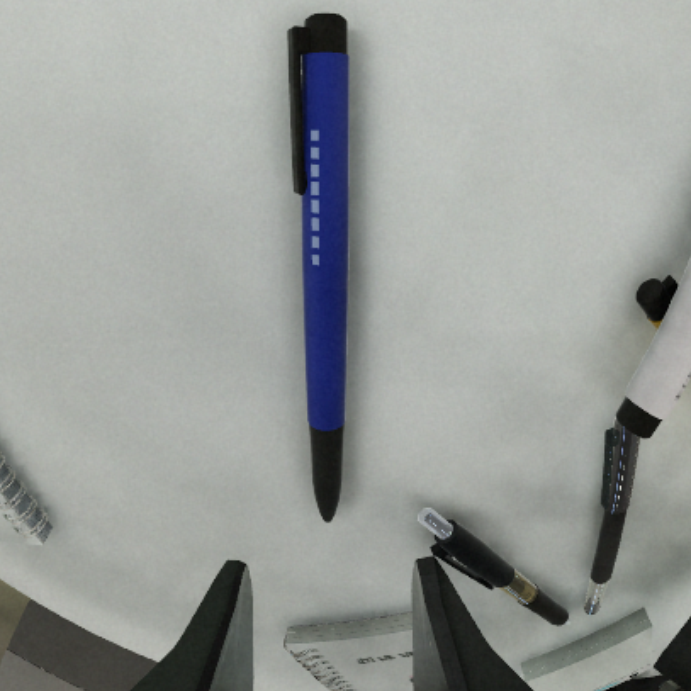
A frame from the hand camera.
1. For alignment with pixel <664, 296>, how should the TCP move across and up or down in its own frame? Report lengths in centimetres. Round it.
9 cm right and 7 cm up
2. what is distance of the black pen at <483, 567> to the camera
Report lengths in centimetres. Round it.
approximately 13 cm
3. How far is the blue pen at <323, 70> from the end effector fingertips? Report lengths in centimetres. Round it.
approximately 12 cm
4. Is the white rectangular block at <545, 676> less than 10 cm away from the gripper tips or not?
no
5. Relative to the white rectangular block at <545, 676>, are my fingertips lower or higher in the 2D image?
higher
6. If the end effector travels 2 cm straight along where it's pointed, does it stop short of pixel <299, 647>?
yes
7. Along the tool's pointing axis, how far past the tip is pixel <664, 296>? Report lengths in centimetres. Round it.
approximately 2 cm
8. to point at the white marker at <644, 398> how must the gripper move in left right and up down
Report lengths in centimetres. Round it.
8 cm right and 4 cm up
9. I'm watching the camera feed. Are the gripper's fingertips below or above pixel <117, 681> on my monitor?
above
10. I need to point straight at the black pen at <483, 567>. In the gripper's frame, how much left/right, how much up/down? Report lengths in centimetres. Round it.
5 cm right and 4 cm down
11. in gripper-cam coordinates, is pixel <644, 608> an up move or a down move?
down
